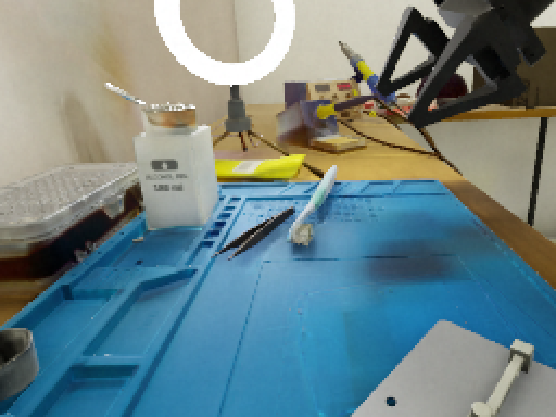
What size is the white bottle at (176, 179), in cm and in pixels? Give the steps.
Actual span ≈ 8.0 cm
Opposite edges: (171, 134), (183, 227)
Apparent span = √((183 - 171)² + (227 - 134)²) = 94 px
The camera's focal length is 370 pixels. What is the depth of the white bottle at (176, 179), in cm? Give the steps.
Distance from the camera = focal length · actual span / apparent span = 370 · 8.0 / 94 = 31.5 cm
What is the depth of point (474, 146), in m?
1.549
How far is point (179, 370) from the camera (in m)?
0.170
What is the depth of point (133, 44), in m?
0.583
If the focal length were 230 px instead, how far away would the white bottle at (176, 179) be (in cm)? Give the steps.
Distance from the camera = focal length · actual span / apparent span = 230 · 8.0 / 94 = 19.6 cm
